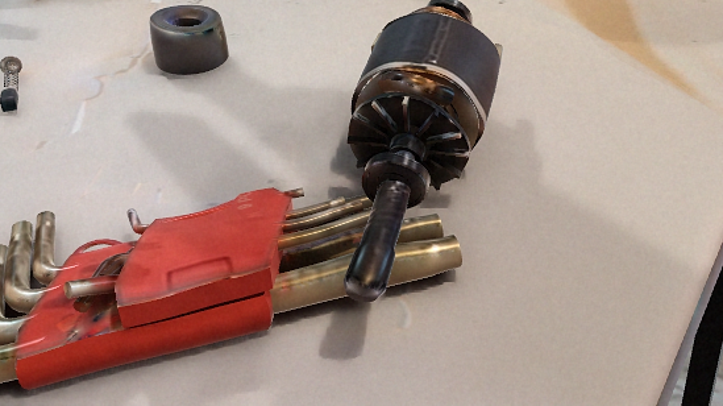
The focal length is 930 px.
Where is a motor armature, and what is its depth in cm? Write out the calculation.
Pixel: (414, 125)
Endpoints: (349, 128), (462, 171)
Size in pixels = sqrt((462 - 349)^2 + (171 - 128)^2) = 121 px
Actual size ≈ 3.5 cm
Depth = focal length * actual size / size in pixels = 930 * 3.5 / 121 = 26.9 cm
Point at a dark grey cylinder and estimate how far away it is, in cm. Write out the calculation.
Pixel: (200, 36)
Endpoints: (151, 45), (224, 33)
Size in pixels = sqrt((224 - 151)^2 + (45 - 33)^2) = 74 px
Actual size ≈ 2.6 cm
Depth = focal length * actual size / size in pixels = 930 * 2.6 / 74 = 32.7 cm
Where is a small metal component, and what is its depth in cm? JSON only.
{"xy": [12, 67], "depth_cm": 33.4}
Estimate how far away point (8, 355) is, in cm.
20.8
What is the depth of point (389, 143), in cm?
26.4
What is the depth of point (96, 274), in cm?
21.9
